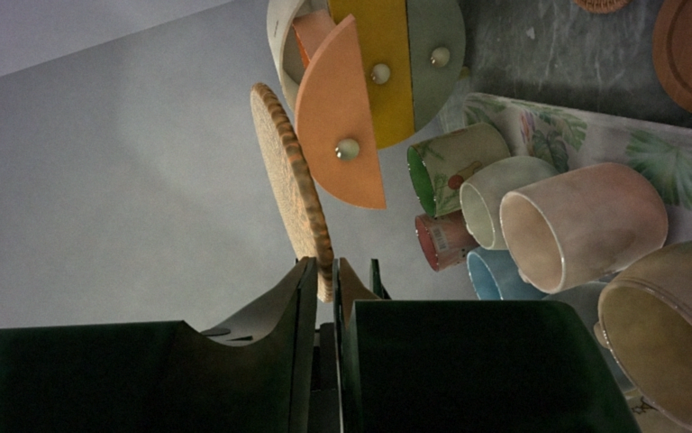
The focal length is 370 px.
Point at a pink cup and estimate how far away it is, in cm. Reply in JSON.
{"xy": [569, 228], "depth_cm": 26.2}
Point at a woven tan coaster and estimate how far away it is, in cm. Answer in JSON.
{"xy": [282, 162], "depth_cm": 15.3}
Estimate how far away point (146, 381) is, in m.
0.031
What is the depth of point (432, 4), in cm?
42.5
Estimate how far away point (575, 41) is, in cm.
31.7
